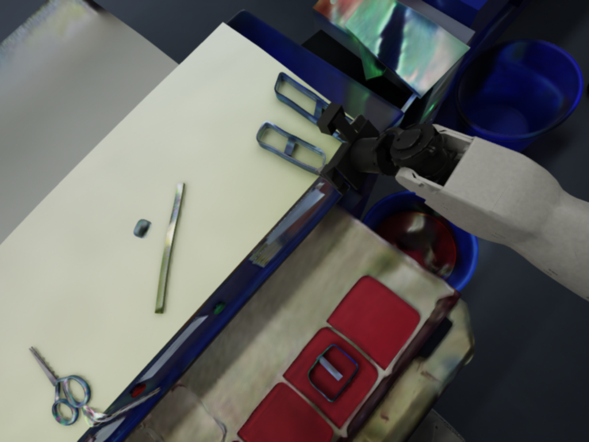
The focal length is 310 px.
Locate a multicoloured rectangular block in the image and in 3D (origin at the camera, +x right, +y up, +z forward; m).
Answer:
(416,64), at (0.328, 0.419, 0.819)

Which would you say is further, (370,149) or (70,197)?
(70,197)

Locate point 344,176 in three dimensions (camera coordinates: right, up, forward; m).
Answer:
(0.086, 0.076, 0.521)

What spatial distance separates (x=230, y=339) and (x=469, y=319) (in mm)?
742

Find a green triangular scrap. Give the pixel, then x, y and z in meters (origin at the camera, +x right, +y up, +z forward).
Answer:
[369, 64], at (0.210, 0.437, 0.853)

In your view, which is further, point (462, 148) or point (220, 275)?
point (220, 275)

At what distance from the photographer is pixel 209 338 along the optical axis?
0.853m

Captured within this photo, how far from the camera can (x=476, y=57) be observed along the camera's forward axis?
1.583 meters

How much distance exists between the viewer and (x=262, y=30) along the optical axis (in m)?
0.895

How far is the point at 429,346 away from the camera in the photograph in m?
0.921

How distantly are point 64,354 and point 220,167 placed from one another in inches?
20.71

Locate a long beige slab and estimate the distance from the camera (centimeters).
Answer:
(454, 343), 92.4 centimeters

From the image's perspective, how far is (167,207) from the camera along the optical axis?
2.343 feet

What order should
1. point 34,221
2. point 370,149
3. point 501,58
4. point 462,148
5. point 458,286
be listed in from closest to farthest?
point 462,148, point 370,149, point 34,221, point 458,286, point 501,58

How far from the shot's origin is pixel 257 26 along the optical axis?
2.953 feet

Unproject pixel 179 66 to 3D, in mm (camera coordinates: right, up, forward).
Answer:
(-309, 413, 816)

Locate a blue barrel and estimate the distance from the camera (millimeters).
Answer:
(532, 91), 1785 millimeters

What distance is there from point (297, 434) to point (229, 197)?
71.5 cm

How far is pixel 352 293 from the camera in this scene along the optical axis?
0.970 meters

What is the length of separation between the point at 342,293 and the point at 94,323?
66.1 centimetres

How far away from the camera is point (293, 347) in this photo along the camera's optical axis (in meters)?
0.940
